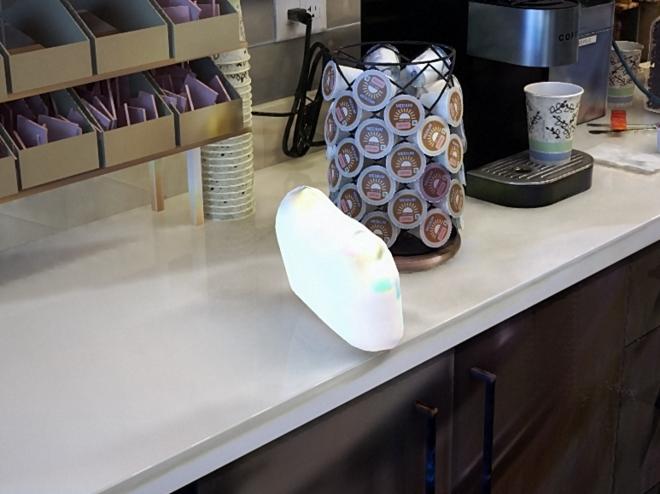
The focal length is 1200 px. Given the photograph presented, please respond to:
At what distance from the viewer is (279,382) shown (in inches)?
50.48

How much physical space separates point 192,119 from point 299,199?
0.230 m

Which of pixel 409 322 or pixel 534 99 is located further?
pixel 534 99

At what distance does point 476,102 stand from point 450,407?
519mm

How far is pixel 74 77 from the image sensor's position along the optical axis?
1384 mm

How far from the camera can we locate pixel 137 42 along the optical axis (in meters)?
1.439

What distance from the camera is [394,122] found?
1487 mm

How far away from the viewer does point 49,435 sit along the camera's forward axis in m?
1.183

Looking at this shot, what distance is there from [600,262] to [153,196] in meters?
0.656

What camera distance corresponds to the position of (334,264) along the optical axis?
1.272 meters

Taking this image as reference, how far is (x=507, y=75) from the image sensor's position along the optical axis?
1832 millimetres

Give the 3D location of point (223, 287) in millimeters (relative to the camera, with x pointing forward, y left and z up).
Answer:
(1520, 136, -52)

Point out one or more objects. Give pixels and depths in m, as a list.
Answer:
- coffee pod carousel (390,142): 1.496 m
- drip tray (528,174): 1.801 m

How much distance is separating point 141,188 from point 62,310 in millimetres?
381

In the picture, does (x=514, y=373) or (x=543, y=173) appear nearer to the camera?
(x=514, y=373)

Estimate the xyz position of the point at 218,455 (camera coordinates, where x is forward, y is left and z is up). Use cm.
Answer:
(119.3, 11.2, -20.8)

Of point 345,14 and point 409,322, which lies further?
point 345,14

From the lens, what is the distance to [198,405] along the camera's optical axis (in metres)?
1.237
